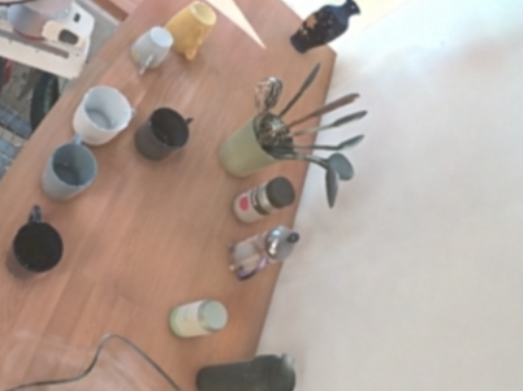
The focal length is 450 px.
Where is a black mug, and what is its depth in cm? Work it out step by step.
Position in the image: (173, 135)
Edge pixels: (141, 155), (181, 115)
Apparent size = √((181 - 141)² + (155 - 115)²) = 57 px
True size ≈ 12.1 cm
Distance from the camera = focal length × true size / apparent size = 450 × 12.1 / 57 = 95.5 cm
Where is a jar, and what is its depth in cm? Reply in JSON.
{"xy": [246, 204], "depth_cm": 102.9}
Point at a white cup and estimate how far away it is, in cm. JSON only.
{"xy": [99, 121], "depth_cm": 88.7}
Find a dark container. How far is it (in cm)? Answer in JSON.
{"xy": [268, 386], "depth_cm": 73.0}
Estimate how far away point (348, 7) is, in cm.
121.6
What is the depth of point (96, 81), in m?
0.911
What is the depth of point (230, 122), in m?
1.132
